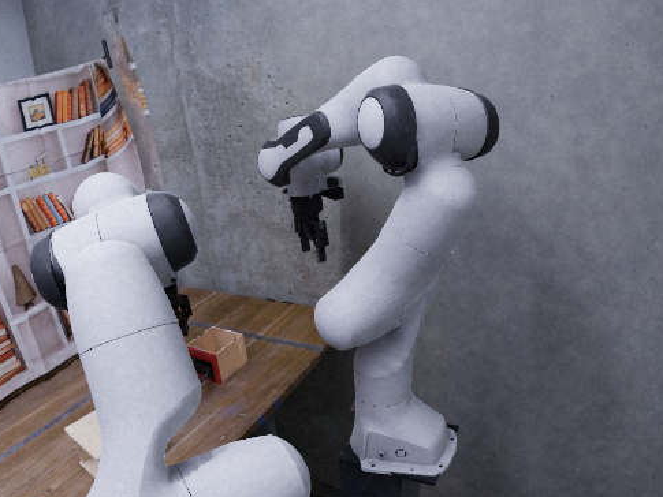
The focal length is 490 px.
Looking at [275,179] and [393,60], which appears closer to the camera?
[393,60]

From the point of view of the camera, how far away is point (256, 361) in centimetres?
129.8

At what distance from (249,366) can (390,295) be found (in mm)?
669

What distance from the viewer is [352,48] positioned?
1.204 m

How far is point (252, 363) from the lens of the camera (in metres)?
1.287

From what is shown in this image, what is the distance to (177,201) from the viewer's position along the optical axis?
1.810 ft

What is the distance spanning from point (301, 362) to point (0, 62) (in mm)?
1895

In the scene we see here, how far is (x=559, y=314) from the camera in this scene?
119.7cm

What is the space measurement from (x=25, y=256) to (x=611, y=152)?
5.109 ft

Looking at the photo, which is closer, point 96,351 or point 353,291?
point 96,351

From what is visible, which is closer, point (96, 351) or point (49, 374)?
point (96, 351)

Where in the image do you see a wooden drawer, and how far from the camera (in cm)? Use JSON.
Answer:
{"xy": [209, 347], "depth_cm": 131.5}

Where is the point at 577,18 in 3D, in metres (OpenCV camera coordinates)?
(0.584, -0.499, 0.929)

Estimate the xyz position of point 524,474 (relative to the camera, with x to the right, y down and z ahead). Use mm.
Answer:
(663, 721, 1402)

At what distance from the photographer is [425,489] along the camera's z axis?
63.79 inches

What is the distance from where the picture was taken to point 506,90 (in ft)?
3.517

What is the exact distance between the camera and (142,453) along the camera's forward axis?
1.270 ft

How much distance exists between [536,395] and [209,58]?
4.647 ft
